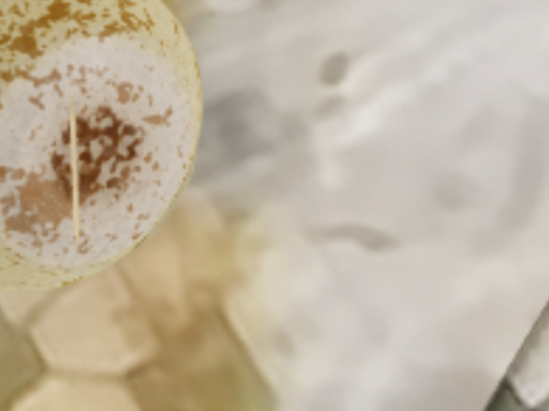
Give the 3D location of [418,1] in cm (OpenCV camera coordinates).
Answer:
(4.8, -6.9, 65.3)

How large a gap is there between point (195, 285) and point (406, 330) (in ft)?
0.251

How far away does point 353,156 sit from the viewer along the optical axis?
0.648 metres

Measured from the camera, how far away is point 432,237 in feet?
2.074

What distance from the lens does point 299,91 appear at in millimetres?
661

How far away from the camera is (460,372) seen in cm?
61.7

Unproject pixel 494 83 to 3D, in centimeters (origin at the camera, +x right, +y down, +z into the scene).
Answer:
(7.2, -4.0, 63.7)

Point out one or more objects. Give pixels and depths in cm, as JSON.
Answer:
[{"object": "round stained container", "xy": [1, 212], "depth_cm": 68.2}]

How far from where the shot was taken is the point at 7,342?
0.675 metres

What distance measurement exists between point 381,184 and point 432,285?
3.9 cm

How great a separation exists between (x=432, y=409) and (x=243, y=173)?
0.107 metres

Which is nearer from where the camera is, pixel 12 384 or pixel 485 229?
pixel 485 229

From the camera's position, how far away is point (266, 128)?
0.662m

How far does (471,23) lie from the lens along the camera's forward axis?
64.4 cm

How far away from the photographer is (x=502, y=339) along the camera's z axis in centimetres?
61.6

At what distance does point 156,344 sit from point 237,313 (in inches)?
1.21
